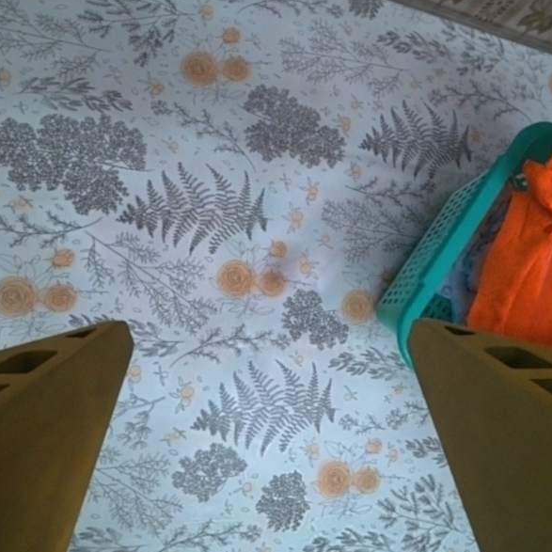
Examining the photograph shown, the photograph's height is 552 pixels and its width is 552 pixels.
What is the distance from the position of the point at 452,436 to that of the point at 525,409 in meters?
0.029

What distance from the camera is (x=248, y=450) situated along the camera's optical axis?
1.038 ft

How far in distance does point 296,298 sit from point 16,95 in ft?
1.172

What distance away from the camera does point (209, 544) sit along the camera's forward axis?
1.028ft

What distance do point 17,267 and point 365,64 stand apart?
44.9cm

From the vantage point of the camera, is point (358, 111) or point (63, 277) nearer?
point (63, 277)

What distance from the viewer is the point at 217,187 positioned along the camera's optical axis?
0.294m

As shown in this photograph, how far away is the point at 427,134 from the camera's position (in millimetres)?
340

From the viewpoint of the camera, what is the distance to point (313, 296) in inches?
12.66

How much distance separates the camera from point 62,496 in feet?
0.227

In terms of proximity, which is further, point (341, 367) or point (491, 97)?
point (491, 97)

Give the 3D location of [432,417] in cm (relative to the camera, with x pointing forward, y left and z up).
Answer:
(8.8, -4.6, -4.1)

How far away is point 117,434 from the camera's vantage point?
289mm

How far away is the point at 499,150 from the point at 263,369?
416 mm

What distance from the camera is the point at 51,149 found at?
0.260 m

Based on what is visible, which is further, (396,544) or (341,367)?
(396,544)

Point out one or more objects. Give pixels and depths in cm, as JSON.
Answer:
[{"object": "teal plastic basket", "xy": [537, 137], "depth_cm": 24.6}]

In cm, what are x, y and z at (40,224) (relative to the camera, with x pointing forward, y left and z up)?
(26.3, 23.6, 5.4)
